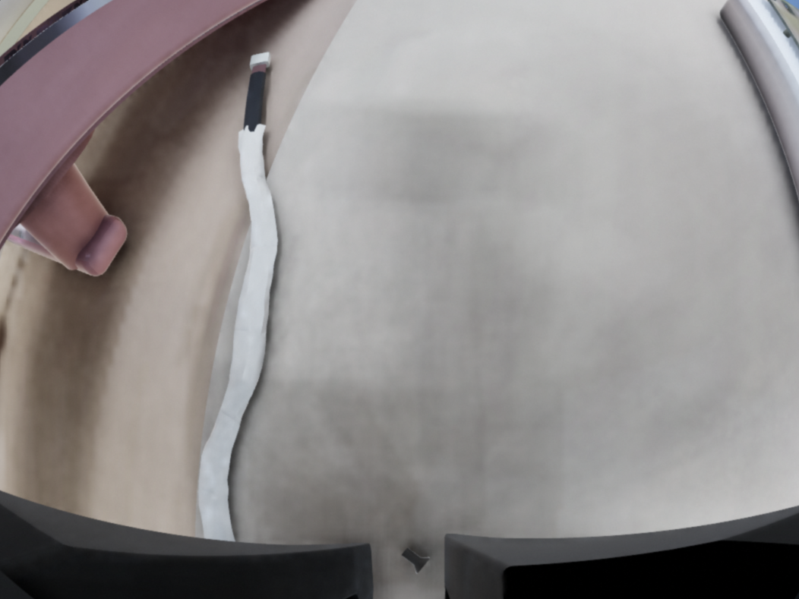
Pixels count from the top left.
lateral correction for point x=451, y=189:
Right by 1.0 cm
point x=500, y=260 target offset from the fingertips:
Right by 2.2 cm, then up by 7.2 cm, then forward by 0.9 cm
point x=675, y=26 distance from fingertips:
21.6 cm
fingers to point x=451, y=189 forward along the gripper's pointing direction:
1.0 cm
